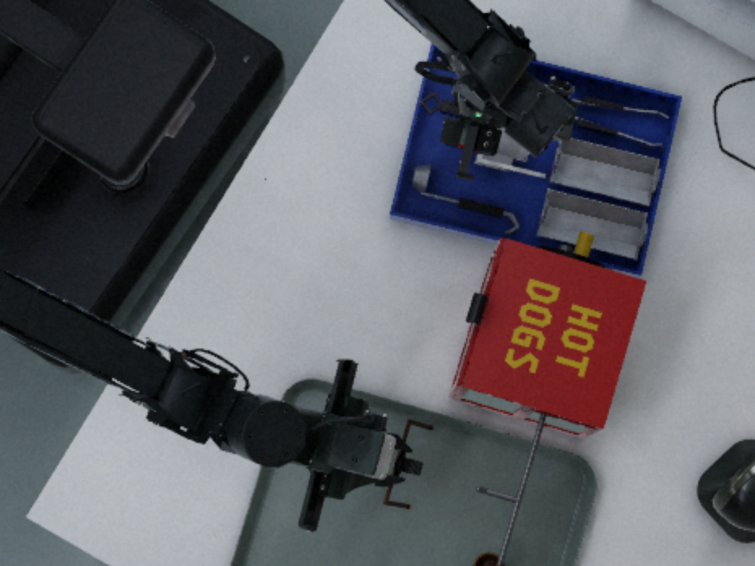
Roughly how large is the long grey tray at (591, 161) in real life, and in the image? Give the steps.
Physical size ≈ 11.5 cm
Edge pixels: (554, 158), (657, 184)
Size in the image = √((657 - 554)² + (184 - 158)²) = 106 px
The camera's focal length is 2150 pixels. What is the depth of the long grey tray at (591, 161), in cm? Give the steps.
Distance = focal length × physical size / size in the image = 2150 × 11.5 / 106 = 233.3 cm
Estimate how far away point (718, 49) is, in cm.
240.6
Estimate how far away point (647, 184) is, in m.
2.361
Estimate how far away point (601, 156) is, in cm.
235.5
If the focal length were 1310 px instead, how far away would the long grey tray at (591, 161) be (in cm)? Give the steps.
Distance = focal length × physical size / size in the image = 1310 × 11.5 / 106 = 142.1 cm
